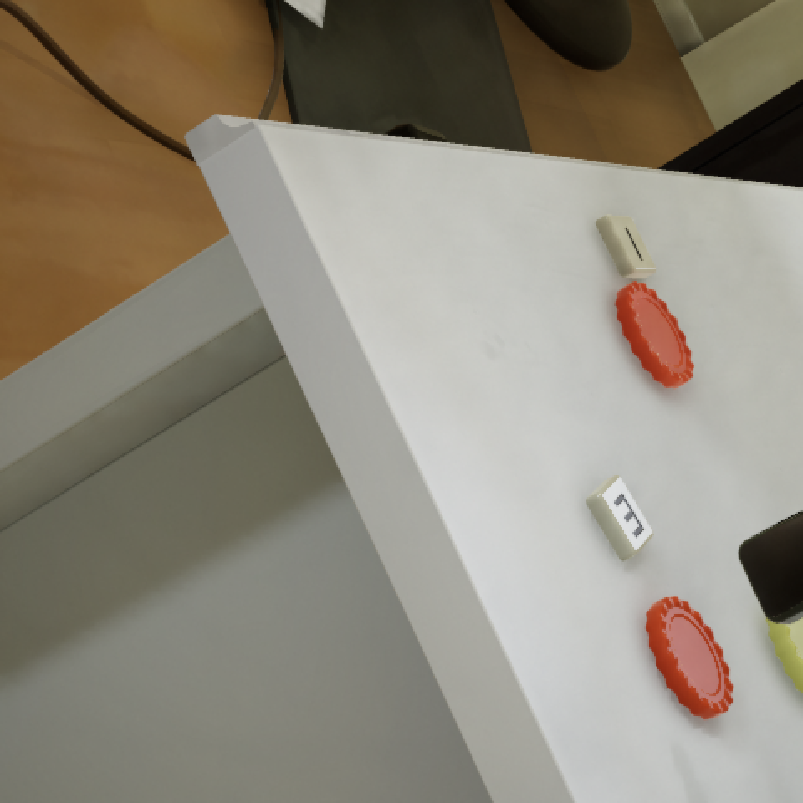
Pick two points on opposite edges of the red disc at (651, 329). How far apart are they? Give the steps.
Real size ≈ 3.2 cm
Edge pixels: (629, 284), (679, 386)
Size in the image = sqrt((679 - 629)^2 + (386 - 284)^2) = 114 px
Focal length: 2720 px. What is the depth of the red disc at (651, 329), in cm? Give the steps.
Distance = focal length * real size / size in the image = 2720 * 3.2 / 114 = 76.4 cm
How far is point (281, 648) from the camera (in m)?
0.689
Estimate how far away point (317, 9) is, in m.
2.220
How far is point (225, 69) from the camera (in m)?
2.083
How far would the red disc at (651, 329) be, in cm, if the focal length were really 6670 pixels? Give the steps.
Distance = focal length * real size / size in the image = 6670 * 3.2 / 114 = 187.2 cm
